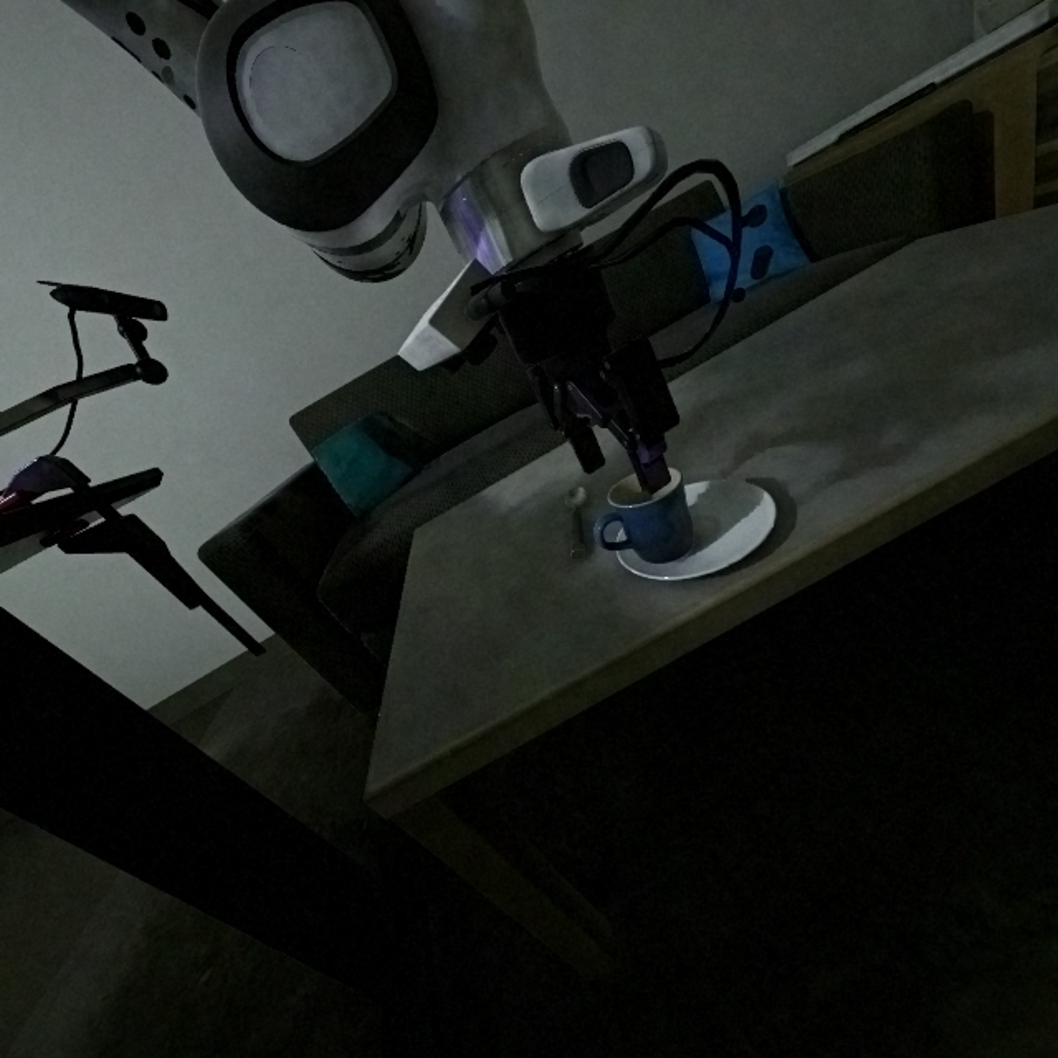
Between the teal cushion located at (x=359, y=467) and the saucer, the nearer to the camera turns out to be the saucer.
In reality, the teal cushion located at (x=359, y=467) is twenty-five centimetres wide.
